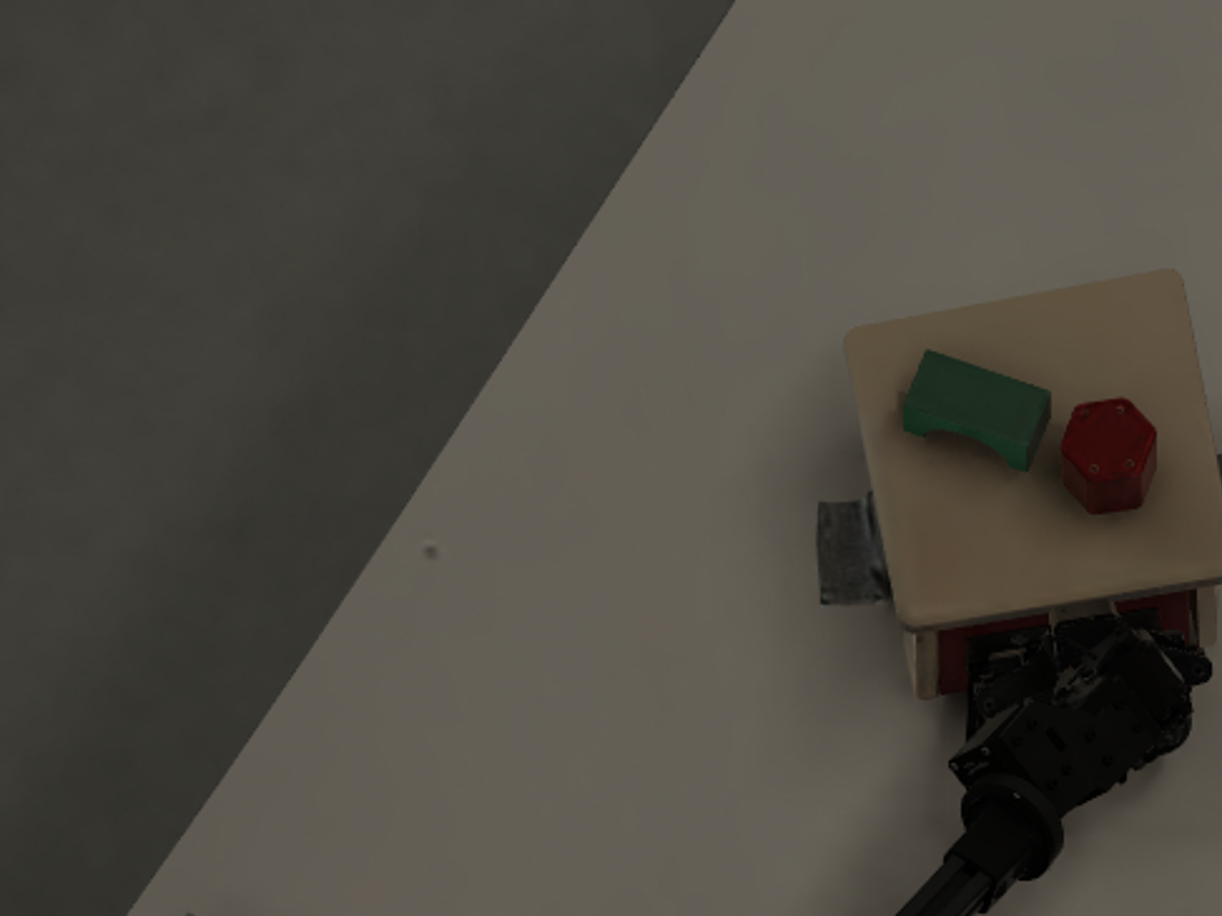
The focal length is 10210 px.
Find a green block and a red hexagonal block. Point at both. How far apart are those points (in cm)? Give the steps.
Green block: pixel (944, 395), depth ≈ 449.4 cm
Red hexagonal block: pixel (1100, 483), depth ≈ 447.1 cm
Offset across the image ≈ 7.9 cm
Depth offset = 449.4 - 447.1 = 2.3 cm
Total distance = √(offset across the image² + depth offset²) = √(7.9² + 2.3²) = 8.2 cm
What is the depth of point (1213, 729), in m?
4.586
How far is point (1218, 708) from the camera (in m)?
4.589
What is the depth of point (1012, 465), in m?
4.511
